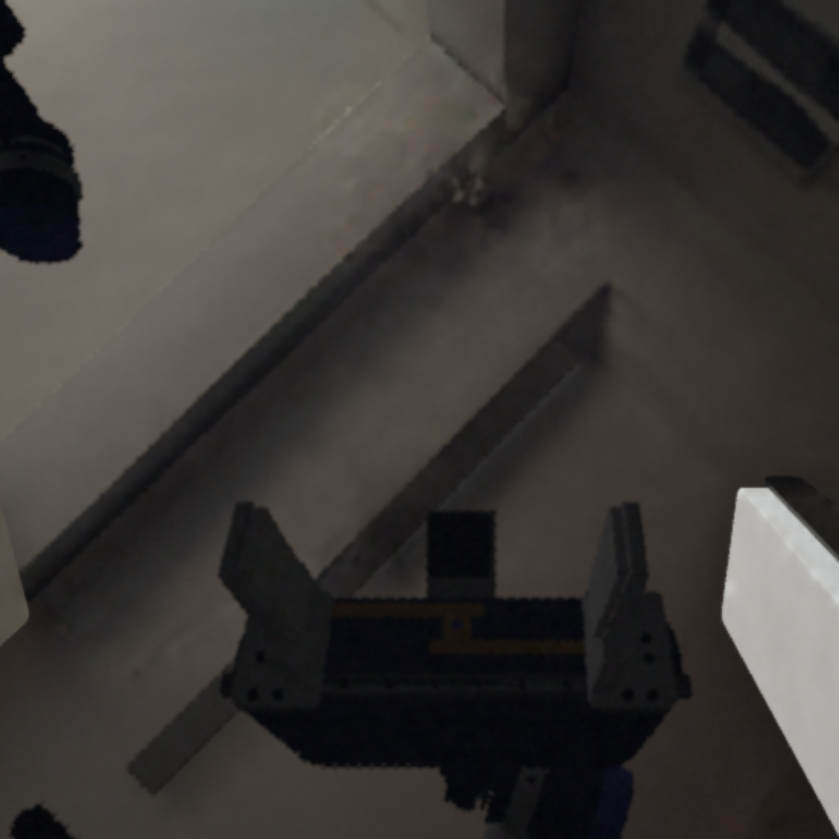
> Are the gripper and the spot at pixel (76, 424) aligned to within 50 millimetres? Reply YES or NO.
NO.
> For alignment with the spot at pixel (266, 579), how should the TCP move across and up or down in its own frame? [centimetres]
Left: 2.5 centimetres; down: 2.4 centimetres.
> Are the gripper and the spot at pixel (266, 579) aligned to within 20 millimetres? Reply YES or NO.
NO.
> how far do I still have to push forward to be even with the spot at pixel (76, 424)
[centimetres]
4.5 centimetres.
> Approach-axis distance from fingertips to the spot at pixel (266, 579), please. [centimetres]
3.3 centimetres.
